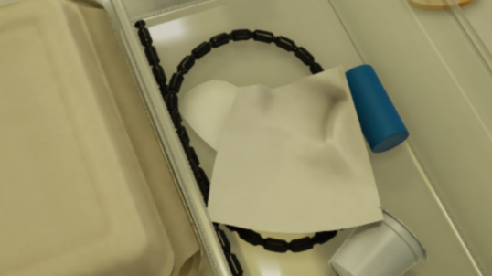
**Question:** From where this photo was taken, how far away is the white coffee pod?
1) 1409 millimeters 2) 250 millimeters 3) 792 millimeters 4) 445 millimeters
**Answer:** 4

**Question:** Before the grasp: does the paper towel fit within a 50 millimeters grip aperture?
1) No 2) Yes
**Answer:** 1

